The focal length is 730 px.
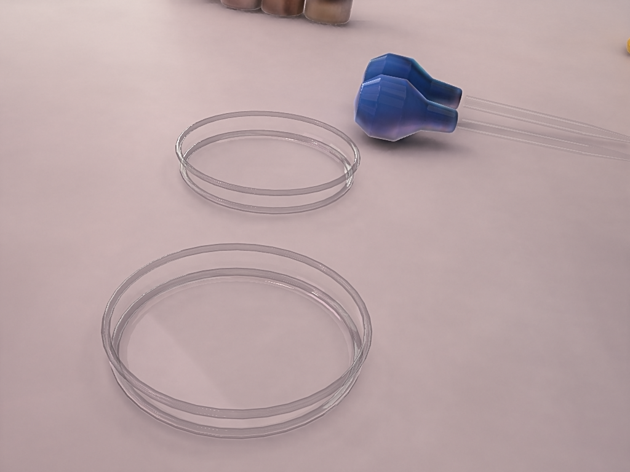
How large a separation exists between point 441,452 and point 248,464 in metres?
0.06

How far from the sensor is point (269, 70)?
0.47m

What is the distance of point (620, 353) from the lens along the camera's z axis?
260mm

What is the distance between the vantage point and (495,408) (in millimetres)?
232

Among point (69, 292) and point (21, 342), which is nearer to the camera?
point (21, 342)

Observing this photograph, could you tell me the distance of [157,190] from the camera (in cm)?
32.9

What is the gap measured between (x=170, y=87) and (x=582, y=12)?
16.55 inches

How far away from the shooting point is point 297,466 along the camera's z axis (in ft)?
0.68

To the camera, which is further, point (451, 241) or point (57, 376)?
point (451, 241)

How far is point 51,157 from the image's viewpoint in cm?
34.7

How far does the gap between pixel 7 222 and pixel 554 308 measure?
0.22m

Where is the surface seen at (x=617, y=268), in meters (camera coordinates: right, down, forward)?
(0.127, 0.014, 0.307)

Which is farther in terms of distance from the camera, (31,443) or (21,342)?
(21,342)

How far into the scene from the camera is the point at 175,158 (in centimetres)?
35.6

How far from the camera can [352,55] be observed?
0.51 meters

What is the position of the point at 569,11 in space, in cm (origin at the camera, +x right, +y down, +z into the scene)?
(23.1, -20.4, 66.5)

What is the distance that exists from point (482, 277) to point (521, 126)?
0.547ft
